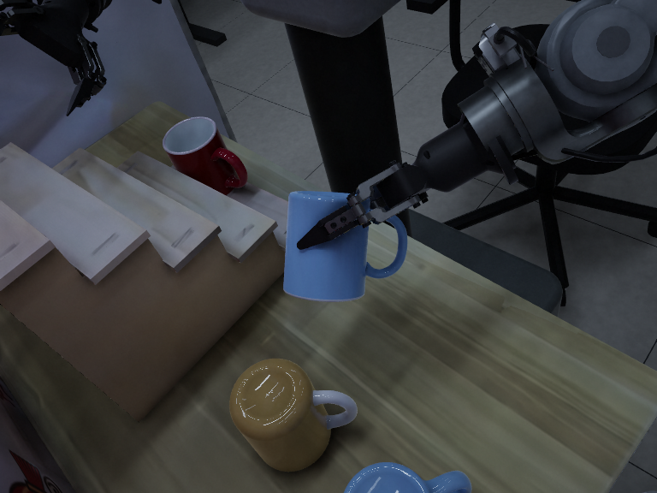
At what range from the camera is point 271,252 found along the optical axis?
28.21 inches

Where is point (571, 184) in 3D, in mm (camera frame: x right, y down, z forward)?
(762, -195, 1724)

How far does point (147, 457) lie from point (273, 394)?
0.666 feet

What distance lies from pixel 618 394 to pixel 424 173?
0.317 meters

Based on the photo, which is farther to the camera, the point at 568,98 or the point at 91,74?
the point at 91,74

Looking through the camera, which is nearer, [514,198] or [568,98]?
[568,98]

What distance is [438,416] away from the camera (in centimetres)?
58.4

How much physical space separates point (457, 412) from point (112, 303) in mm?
375

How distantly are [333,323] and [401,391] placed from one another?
126mm

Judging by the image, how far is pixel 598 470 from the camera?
1.706 ft

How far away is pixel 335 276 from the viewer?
0.495 meters

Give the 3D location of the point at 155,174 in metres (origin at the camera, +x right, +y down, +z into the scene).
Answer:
(-0.246, -0.103, 0.778)

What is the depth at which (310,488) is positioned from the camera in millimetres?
564

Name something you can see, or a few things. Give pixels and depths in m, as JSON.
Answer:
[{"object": "tan mug", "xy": [285, 410], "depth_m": 0.513}, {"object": "wooden tiered shelf", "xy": [166, 255], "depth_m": 0.584}, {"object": "light blue mug", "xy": [309, 274], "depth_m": 0.496}, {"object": "red mug", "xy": [198, 151], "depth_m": 0.738}]

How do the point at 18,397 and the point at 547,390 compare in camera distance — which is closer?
the point at 547,390

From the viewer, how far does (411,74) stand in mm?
2276

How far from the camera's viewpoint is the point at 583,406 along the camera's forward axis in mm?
560

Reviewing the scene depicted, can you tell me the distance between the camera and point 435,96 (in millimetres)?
2151
